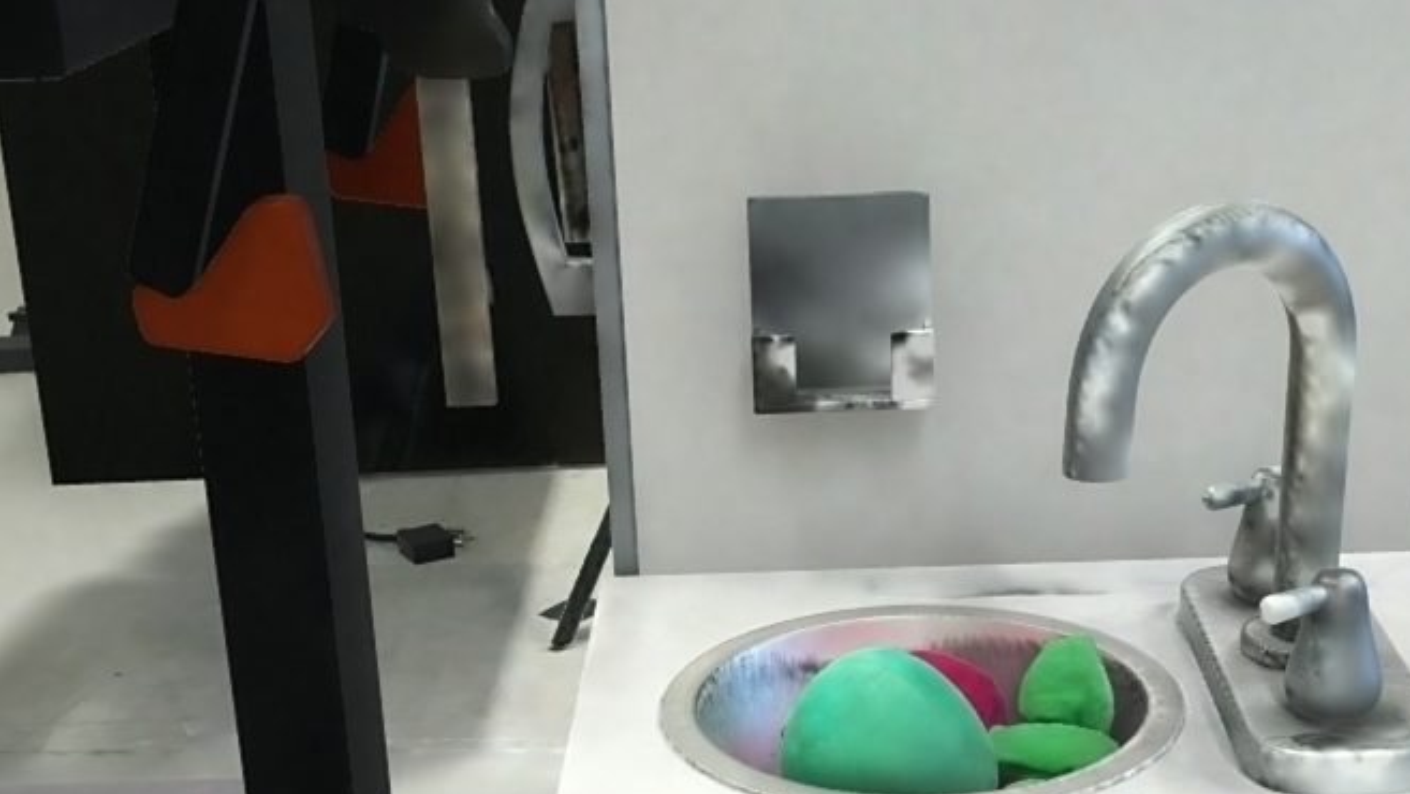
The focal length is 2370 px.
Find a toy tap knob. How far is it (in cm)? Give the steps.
Location: (1338, 681)
Endpoints: (1308, 586), (1352, 720)
Size in pixels = sqrt((1352 - 1308)^2 + (720 - 586)^2) = 141 px
Physical size ≈ 4.3 cm
Distance from the camera = focal length * physical size / size in pixels = 2370 * 4.3 / 141 = 72.3 cm
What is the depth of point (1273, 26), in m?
0.79
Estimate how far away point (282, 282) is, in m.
0.86
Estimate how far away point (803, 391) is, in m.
0.84
